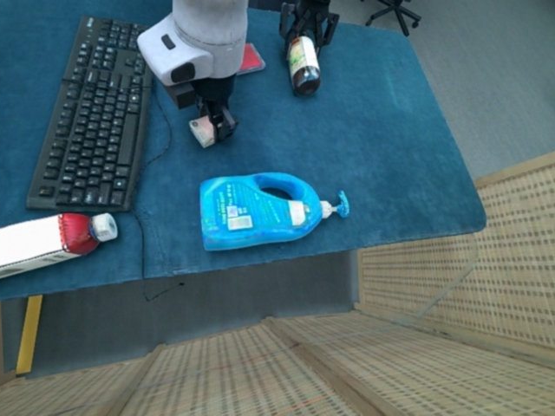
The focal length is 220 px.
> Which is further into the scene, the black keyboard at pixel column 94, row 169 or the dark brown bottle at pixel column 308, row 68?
the dark brown bottle
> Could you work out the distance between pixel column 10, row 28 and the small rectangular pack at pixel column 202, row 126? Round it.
44 cm
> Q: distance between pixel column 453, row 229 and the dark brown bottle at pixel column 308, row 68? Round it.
53 cm
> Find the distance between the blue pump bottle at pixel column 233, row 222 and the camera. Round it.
35 cm
